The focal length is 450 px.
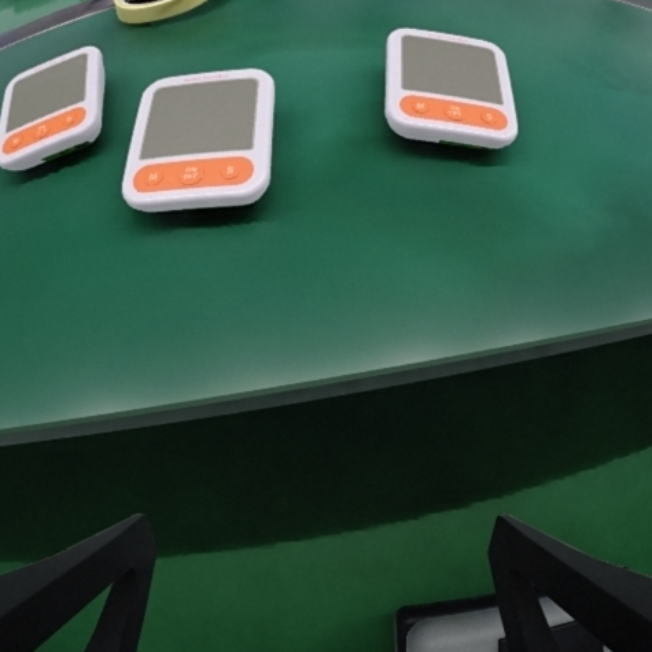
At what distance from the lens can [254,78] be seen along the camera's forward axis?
0.204 m

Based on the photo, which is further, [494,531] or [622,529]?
[622,529]

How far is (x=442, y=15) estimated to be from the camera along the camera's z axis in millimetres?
283

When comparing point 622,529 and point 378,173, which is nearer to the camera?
point 378,173

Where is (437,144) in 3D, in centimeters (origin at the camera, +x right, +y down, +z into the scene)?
(5.9, -9.9, 22.8)

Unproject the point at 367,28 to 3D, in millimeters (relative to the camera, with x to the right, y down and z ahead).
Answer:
(28, -210, 271)

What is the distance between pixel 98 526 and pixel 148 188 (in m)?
0.862

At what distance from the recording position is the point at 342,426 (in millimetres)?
879

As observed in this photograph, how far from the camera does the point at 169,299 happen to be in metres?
0.193

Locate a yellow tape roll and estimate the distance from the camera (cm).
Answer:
[170,8], 26.8 cm

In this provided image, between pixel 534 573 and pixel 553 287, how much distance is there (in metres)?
0.152

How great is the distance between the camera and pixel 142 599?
3.58 inches

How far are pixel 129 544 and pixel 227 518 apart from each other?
0.802 metres

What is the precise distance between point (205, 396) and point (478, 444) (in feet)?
2.638

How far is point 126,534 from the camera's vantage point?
0.089 metres

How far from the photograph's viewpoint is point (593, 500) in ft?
2.670

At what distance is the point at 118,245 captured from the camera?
0.204 meters

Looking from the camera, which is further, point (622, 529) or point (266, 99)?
point (622, 529)
